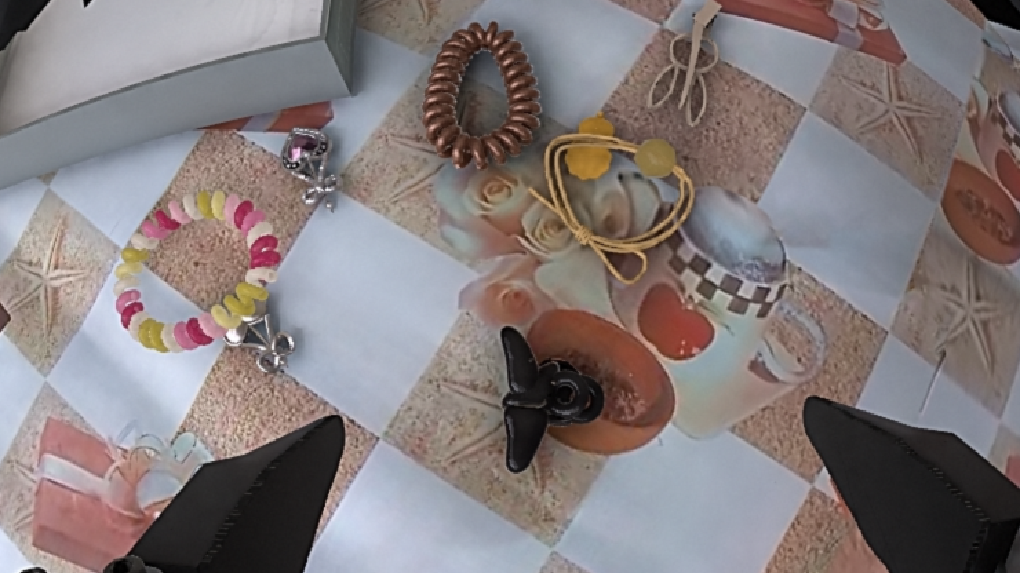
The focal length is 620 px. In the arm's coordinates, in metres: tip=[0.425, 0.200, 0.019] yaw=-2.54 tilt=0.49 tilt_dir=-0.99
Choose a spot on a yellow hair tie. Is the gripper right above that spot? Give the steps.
Yellow hair tie: pixel (598, 132)
Spot straight below the gripper: (562, 415)
Offset right in the image ≈ 0.019 m
Offset up in the image ≈ 0.101 m
Image right, in the arm's axes = (cos(yaw), sin(yaw)) = (cos(-2.54), sin(-2.54)) = (-0.824, -0.566)
Image up, in the arm's axes = (-sin(yaw), cos(yaw)) = (0.566, -0.824)
Move = offset right × image right + offset up × image up = 0.019 × (-0.824, -0.566) + 0.101 × (0.566, -0.824) = (0.042, -0.094) m
Goal = tip + move = (0.425, 0.200) + (0.042, -0.094) = (0.467, 0.106) m
Distance to move = √(0.042² + (-0.094)²) = 0.103 m
Lined up (within 0.02 m)? 0.103 ≥ 0.02, so no
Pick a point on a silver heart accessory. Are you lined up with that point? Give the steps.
Silver heart accessory: pixel (314, 145)
Spot straight below the gripper: (562, 415)
Offset right in the image ≈ -0.085 m
Offset up in the image ≈ 0.102 m
Image right, in the arm's axes = (cos(yaw), sin(yaw)) = (cos(-2.54), sin(-2.54)) = (-0.824, -0.566)
Image up, in the arm's axes = (-sin(yaw), cos(yaw)) = (0.566, -0.824)
Move = offset right × image right + offset up × image up = -0.085 × (-0.824, -0.566) + 0.102 × (0.566, -0.824) = (0.128, -0.036) m
Goal = tip + move = (0.425, 0.200) + (0.128, -0.036) = (0.553, 0.164) m
Distance to move = √(0.128² + (-0.036)²) = 0.133 m
Lined up (within 0.02 m)? 0.133 ≥ 0.02, so no
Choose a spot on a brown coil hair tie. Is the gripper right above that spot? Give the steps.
Brown coil hair tie: pixel (518, 92)
Spot straight below the gripper: (562, 415)
Offset right in the image ≈ -0.010 m
Offset up in the image ≈ 0.115 m
Image right, in the arm's axes = (cos(yaw), sin(yaw)) = (cos(-2.54), sin(-2.54)) = (-0.824, -0.566)
Image up, in the arm's axes = (-sin(yaw), cos(yaw)) = (0.566, -0.824)
Move = offset right × image right + offset up × image up = -0.010 × (-0.824, -0.566) + 0.115 × (0.566, -0.824) = (0.073, -0.089) m
Goal = tip + move = (0.425, 0.200) + (0.073, -0.089) = (0.498, 0.111) m
Distance to move = √(0.073² + (-0.089)²) = 0.115 m
Lined up (within 0.02 m)? 0.115 ≥ 0.02, so no
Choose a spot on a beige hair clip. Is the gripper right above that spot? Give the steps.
Beige hair clip: pixel (703, 28)
Spot straight below the gripper: (562, 415)
Offset right in the image ≈ 0.066 m
Offset up in the image ≈ 0.155 m
Image right, in the arm's axes = (cos(yaw), sin(yaw)) = (cos(-2.54), sin(-2.54)) = (-0.824, -0.566)
Image up, in the arm's axes = (-sin(yaw), cos(yaw)) = (0.566, -0.824)
Move = offset right × image right + offset up × image up = 0.066 × (-0.824, -0.566) + 0.155 × (0.566, -0.824) = (0.033, -0.165) m
Goal = tip + move = (0.425, 0.200) + (0.033, -0.165) = (0.458, 0.035) m
Distance to move = √(0.033² + (-0.165)²) = 0.168 m
Lined up (within 0.02 m)? 0.168 ≥ 0.02, so no
